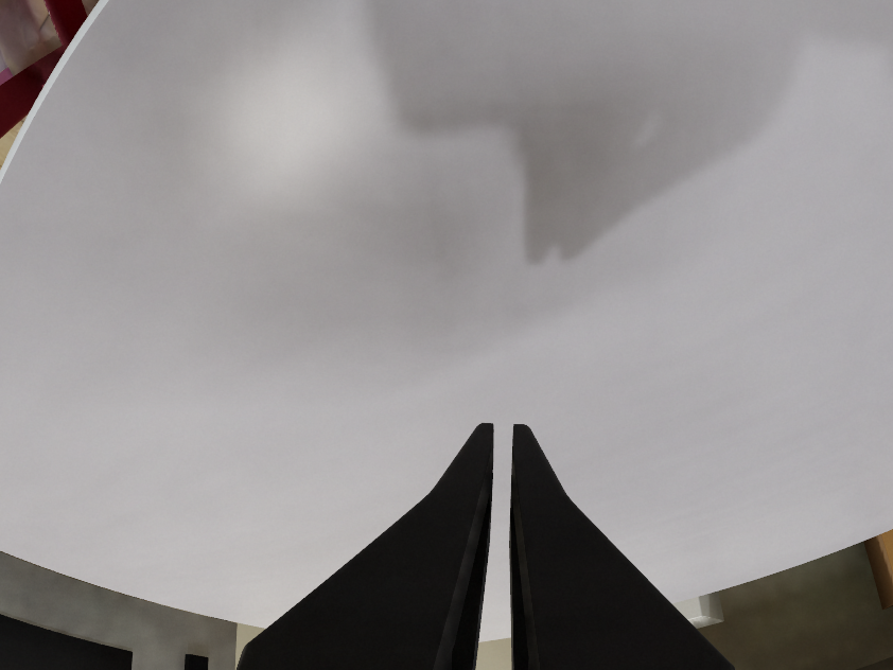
Relative to the end effector, the spot at pixel (366, 453) falls on the left.
Counting only the direction the gripper points, the spot at pixel (329, 90) is ahead of the jaw tips by 1.2 centimeters.
The gripper's remaining advance to be level with the spot at pixel (366, 453) is 5.8 centimeters.
To be level with the spot at pixel (347, 490), the gripper must still advance 6.8 centimeters.
To center on the spot at pixel (329, 90), the arm must translate left.
